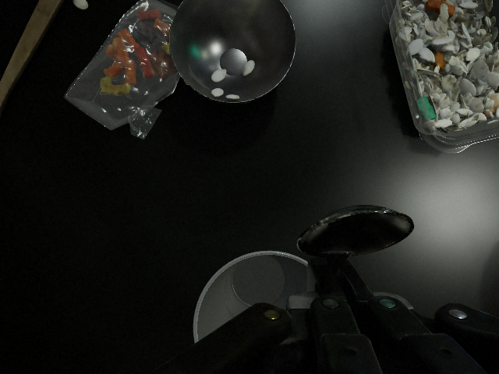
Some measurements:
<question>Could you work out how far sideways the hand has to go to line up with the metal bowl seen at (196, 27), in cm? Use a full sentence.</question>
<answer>In the left-right direction, the metal bowl seen at (196, 27) is displaced from the claw by 8.1 cm left.</answer>
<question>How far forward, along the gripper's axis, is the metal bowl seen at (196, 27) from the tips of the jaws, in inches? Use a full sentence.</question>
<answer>The approach depth from the fingertips to the metal bowl seen at (196, 27) is about 11.6 in.</answer>
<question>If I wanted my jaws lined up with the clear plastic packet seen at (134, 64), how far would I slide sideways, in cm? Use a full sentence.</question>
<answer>The left-right offset of the clear plastic packet seen at (134, 64) with respect to the end effector is 14.4 cm left.</answer>
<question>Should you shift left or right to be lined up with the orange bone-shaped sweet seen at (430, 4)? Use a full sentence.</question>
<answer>The lateral correction needed for the orange bone-shaped sweet seen at (430, 4) is to the right.</answer>
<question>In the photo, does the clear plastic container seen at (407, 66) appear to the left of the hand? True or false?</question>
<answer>false</answer>
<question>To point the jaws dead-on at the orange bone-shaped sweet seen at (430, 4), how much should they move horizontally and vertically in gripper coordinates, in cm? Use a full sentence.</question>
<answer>In the end effector's frame, pointing the fingers straight at the orange bone-shaped sweet seen at (430, 4) calls for a shift of 16.3 cm right and 16.9 cm up.</answer>
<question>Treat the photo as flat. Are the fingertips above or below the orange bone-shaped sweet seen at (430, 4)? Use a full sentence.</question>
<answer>In the photo, the fingertips are below the orange bone-shaped sweet seen at (430, 4).</answer>
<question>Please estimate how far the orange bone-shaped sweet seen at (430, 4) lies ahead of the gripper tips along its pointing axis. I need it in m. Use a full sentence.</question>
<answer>The along-axis distance from the fingertips to the orange bone-shaped sweet seen at (430, 4) works out to 0.292 m.</answer>
